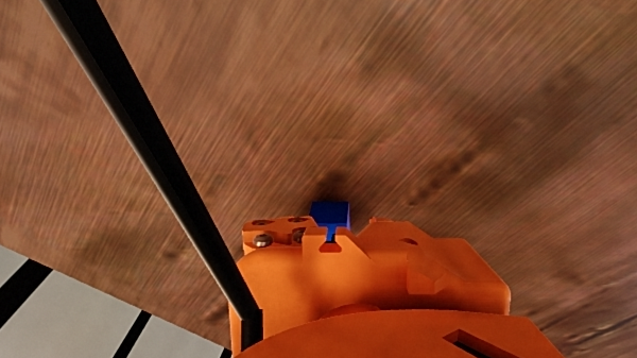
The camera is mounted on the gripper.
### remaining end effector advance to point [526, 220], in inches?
about 0.3 inches

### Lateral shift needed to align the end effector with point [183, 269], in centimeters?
9.6 centimeters left

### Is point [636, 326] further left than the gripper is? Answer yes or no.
no

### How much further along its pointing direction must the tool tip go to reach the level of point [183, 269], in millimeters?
about 32 millimeters

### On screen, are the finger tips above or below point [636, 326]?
above

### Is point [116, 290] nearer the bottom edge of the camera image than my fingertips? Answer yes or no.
yes

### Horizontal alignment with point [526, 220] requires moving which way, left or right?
right

